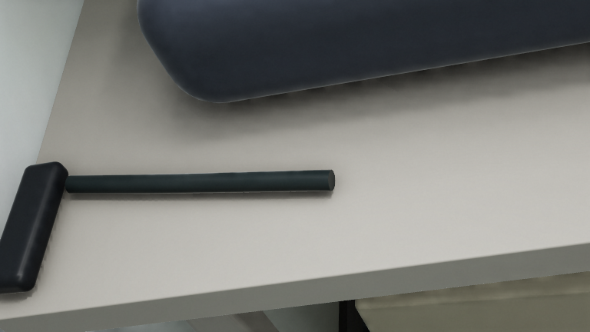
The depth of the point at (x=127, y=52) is 47.3 cm.
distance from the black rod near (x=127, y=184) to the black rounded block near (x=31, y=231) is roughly 5.3 cm
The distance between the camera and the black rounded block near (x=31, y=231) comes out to 38.8 cm.
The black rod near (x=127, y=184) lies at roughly 39.2 cm from the camera.
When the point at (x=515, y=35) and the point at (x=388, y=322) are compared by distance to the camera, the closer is the point at (x=515, y=35).
